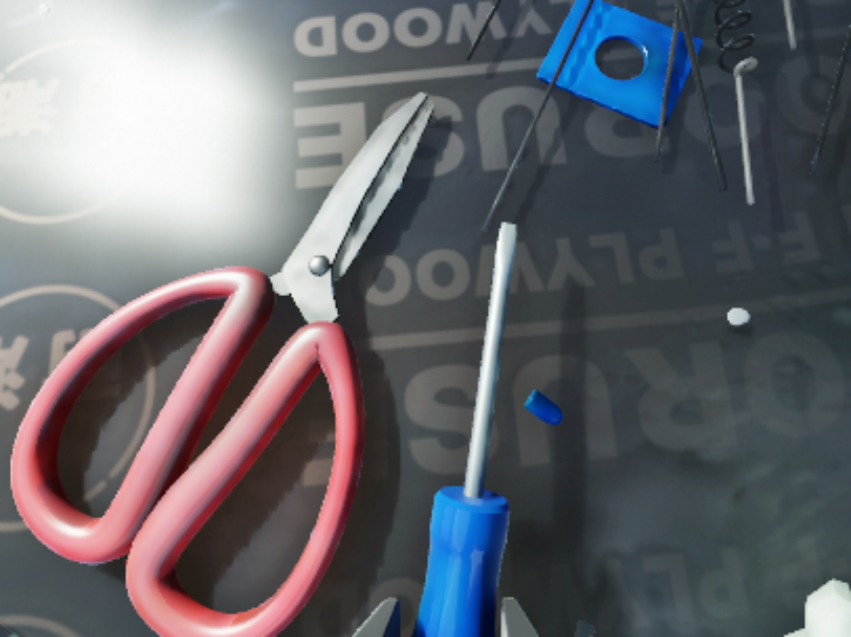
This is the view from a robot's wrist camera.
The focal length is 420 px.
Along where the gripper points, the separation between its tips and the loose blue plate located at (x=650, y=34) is 5.4 cm.
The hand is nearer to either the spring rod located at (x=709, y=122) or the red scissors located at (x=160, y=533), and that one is the red scissors.
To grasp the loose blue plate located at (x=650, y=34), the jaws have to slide right.
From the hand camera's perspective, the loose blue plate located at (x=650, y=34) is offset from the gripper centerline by 14.3 cm up.
